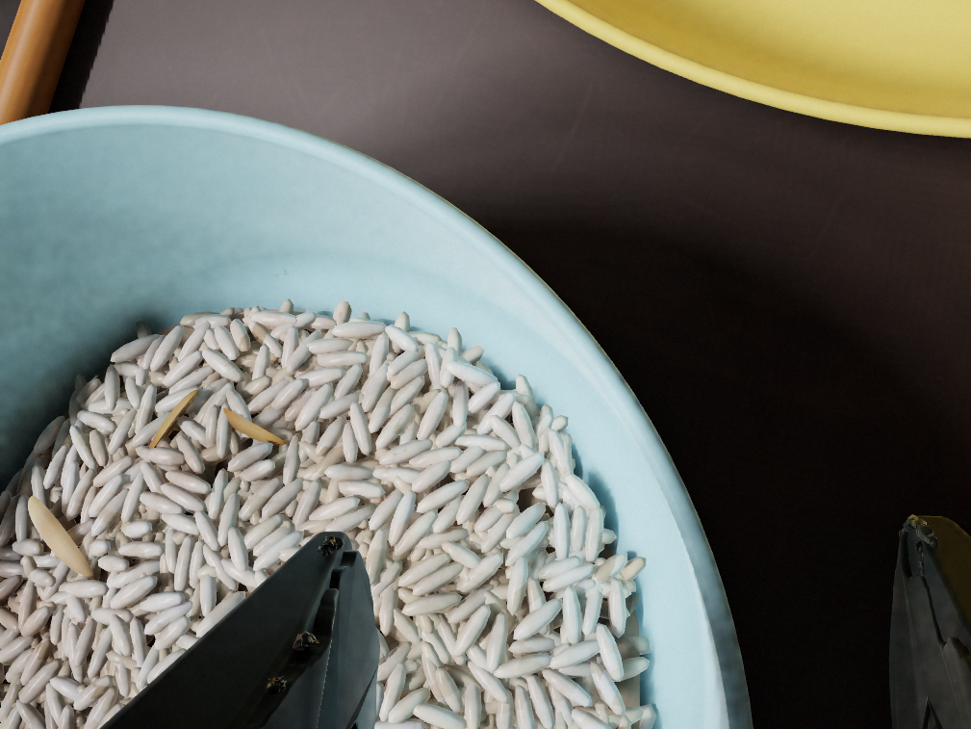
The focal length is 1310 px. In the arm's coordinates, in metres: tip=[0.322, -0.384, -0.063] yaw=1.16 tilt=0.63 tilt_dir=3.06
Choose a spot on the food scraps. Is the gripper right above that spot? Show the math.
Food scraps: at (356, 453)
Spot straight below the gripper: (688, 554)
Gap right in the picture ≈ -0.042 m
Gap up in the picture ≈ 0.009 m
Picture right, in the arm's axes = (cos(yaw), sin(yaw)) = (cos(1.16), sin(1.16)) = (0.399, 0.917)
Picture up, in the arm's axes = (-sin(yaw), cos(yaw)) = (-0.917, 0.399)
Move = gap right * picture right + gap up * picture up = -0.042 * (0.399, 0.917) + 0.009 * (-0.917, 0.399) = (-0.025, -0.035) m
Goal = tip + move = (0.322, -0.384) + (-0.025, -0.035) = (0.297, -0.419) m
Length of the move = sqrt((-0.025)^2 + (-0.035)^2) = 0.043 m
Lined up (within 0.02 m)? 0.043 >= 0.02, so no
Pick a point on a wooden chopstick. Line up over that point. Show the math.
Wooden chopstick: at (24, 80)
Spot straight below the gripper: (688, 554)
Gap right in the picture ≈ -0.091 m
Gap up in the picture ≈ 0.058 m
Picture right, in the arm's axes = (cos(yaw), sin(yaw)) = (cos(1.16), sin(1.16)) = (0.399, 0.917)
Picture up, in the arm's axes = (-sin(yaw), cos(yaw)) = (-0.917, 0.399)
Move = gap right * picture right + gap up * picture up = -0.091 * (0.399, 0.917) + 0.058 * (-0.917, 0.399) = (-0.089, -0.060) m
Goal = tip + move = (0.322, -0.384) + (-0.089, -0.060) = (0.233, -0.444) m
Length of the move = sqrt((-0.089)^2 + (-0.060)^2) = 0.107 m
Lined up before moving (within 0.02 m)? 0.107 >= 0.02, so no
